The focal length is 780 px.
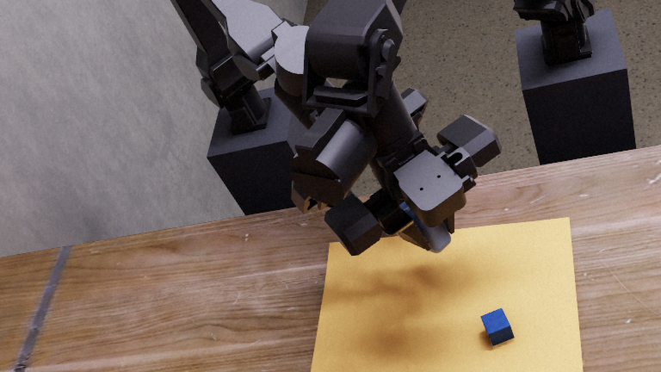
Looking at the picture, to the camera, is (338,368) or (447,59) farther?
(447,59)

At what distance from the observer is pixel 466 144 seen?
76.2 cm

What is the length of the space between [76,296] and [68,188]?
49.9 cm

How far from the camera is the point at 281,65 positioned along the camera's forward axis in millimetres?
803

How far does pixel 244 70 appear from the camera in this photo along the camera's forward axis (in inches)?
35.69

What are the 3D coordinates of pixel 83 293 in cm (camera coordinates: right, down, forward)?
(-35.8, 15.6, 112.7)

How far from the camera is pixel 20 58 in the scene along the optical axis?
1509mm

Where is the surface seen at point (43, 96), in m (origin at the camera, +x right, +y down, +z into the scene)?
(-0.575, -0.180, 1.552)

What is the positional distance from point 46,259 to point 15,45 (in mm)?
514

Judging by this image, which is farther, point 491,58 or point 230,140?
point 491,58

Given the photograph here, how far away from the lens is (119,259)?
114.9 cm

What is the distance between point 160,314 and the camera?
1.04 m

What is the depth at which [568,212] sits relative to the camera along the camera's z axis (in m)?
0.92

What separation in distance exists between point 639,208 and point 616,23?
5.574 feet

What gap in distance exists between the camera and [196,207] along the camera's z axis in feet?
6.66

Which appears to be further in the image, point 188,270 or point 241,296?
point 188,270

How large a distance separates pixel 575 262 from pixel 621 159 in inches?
6.27
